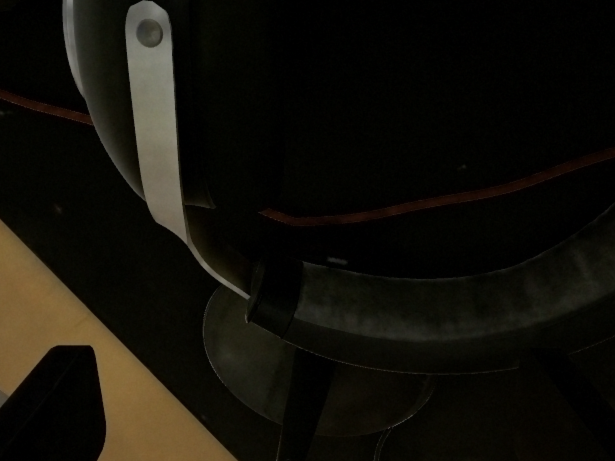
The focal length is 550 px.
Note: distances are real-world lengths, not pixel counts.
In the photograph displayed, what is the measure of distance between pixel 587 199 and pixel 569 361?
0.15 metres

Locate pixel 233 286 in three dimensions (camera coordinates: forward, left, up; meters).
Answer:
(0.202, 0.027, -0.021)

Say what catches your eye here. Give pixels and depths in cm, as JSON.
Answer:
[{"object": "red cable", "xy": [295, 222], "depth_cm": 25.0}, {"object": "black headphones", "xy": [200, 62], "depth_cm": 12.6}]

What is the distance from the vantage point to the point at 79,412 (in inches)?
3.67

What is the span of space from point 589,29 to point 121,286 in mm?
248

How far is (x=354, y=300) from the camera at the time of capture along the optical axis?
0.690ft

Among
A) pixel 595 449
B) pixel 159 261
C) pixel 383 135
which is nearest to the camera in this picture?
pixel 595 449

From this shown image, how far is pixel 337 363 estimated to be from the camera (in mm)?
264

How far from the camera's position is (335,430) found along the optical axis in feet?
0.96

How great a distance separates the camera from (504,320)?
0.20 m

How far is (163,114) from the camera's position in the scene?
0.13m

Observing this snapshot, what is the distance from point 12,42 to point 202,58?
0.16m

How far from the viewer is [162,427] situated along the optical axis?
36.3 cm

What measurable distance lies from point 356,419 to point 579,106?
183mm

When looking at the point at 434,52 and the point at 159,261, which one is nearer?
the point at 434,52

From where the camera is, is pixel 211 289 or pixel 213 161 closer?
pixel 213 161

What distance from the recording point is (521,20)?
0.20 metres

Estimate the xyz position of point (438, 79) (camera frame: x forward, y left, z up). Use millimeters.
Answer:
(211, -50, 58)
